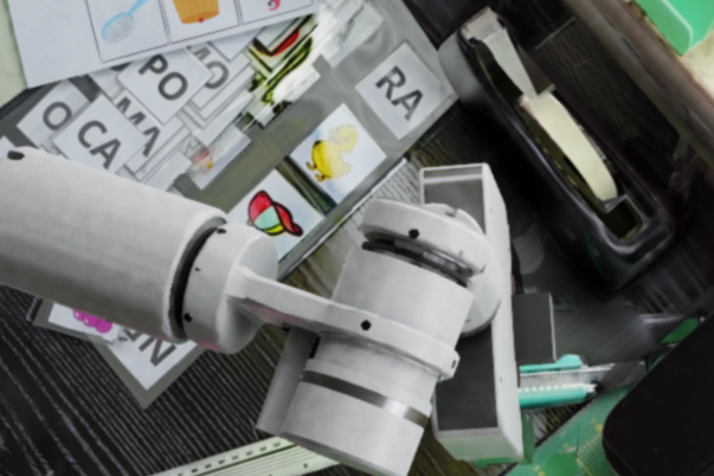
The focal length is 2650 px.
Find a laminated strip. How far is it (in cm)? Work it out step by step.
Position in the image: (388, 84)
Edges: (288, 90), (381, 185)
Size in the image = √((381 - 288)² + (185 - 90)²) = 133 px
Actual size ≈ 9.3 cm
Depth = focal length × actual size / size in the image = 2650 × 9.3 / 133 = 185.3 cm
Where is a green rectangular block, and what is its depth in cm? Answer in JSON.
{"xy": [702, 6], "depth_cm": 160.2}
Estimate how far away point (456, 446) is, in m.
1.51
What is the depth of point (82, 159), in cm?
184.4
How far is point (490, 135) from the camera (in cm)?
181.0
